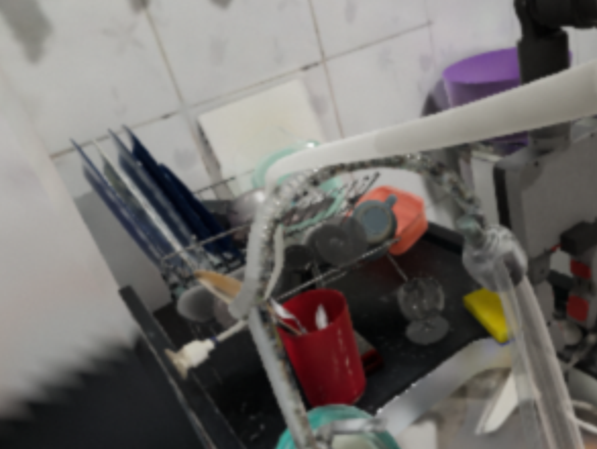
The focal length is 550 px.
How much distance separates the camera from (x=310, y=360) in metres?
0.66

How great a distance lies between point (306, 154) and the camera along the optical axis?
183 millimetres

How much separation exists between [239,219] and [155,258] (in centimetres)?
11.8

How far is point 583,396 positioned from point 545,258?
0.674 feet

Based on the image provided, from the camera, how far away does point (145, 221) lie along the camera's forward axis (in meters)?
0.76

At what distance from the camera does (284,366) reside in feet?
1.08

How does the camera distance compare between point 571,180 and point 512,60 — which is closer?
point 571,180

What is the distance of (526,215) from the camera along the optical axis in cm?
55.8

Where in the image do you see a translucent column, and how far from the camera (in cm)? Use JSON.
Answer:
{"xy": [500, 254], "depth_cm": 39.5}

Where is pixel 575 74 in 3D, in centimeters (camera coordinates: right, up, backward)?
(3.4, 1.9, -6.4)

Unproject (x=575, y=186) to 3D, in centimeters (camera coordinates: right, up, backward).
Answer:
(31.3, 4.3, -57.9)

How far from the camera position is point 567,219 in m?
0.59

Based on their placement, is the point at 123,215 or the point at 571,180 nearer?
the point at 571,180

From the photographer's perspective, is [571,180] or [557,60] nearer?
[557,60]

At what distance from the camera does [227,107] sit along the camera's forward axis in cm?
103.7

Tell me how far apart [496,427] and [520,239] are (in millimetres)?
253

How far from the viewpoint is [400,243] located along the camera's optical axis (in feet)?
3.14

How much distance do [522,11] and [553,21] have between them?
0.03 meters
